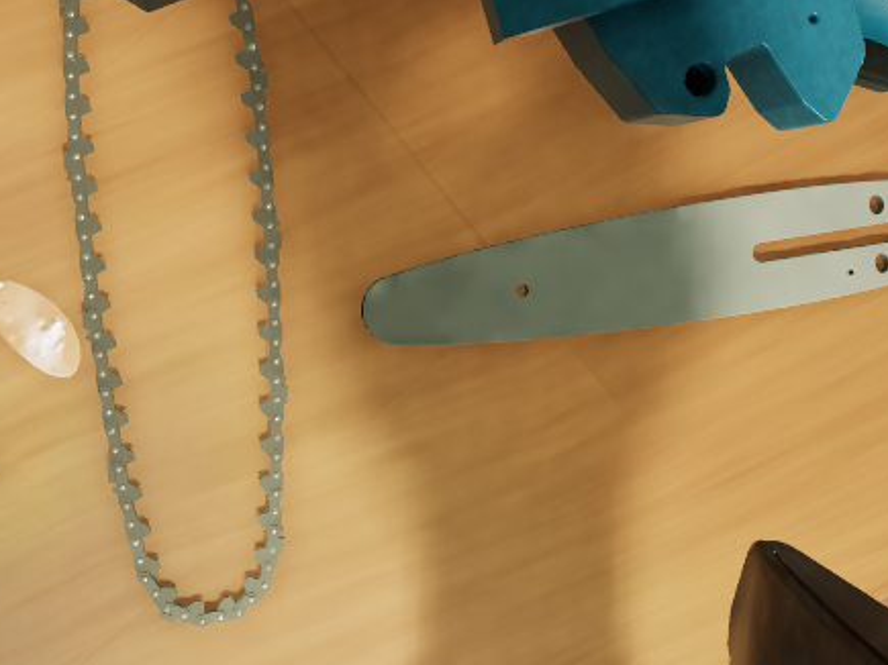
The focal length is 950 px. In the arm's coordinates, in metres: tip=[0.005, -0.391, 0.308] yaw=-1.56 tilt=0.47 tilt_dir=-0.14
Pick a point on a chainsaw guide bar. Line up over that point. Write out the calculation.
Chainsaw guide bar: at (582, 268)
Going straight down, the gripper lands at: (296, 367)
Gap right in the picture ≈ 0.095 m
Gap up in the picture ≈ 0.031 m
Picture right, in the arm's axes = (cos(yaw), sin(yaw)) = (cos(-1.56), sin(-1.56)) = (0.011, -1.000)
Picture up, in the arm's axes = (-sin(yaw), cos(yaw)) = (1.000, 0.011)
Move = gap right × picture right + gap up × picture up = 0.095 × (0.011, -1.000) + 0.031 × (1.000, 0.011) = (0.032, -0.095) m
Target = tip + move = (0.005, -0.391) + (0.032, -0.095) = (0.037, -0.486) m
Distance to move = √(0.032² + (-0.095)²) = 0.100 m
Lined up before the move (within 0.02 m)? 0.100 ≥ 0.02, so no
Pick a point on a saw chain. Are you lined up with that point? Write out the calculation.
Saw chain: at (127, 455)
Going straight down, the gripper lands at: (296, 367)
Gap right in the picture ≈ -0.054 m
Gap up in the picture ≈ -0.027 m
Picture right, in the arm's axes = (cos(yaw), sin(yaw)) = (cos(-1.56), sin(-1.56)) = (0.011, -1.000)
Picture up, in the arm's axes = (-sin(yaw), cos(yaw)) = (1.000, 0.011)
Move = gap right × picture right + gap up × picture up = -0.054 × (0.011, -1.000) + (-0.027) × (1.000, 0.011) = (-0.028, 0.054) m
Target = tip + move = (0.005, -0.391) + (-0.028, 0.054) = (-0.023, -0.337) m
Distance to move = √((-0.028)² + 0.054²) = 0.061 m
Lined up (within 0.02 m)? 0.061 ≥ 0.02, so no
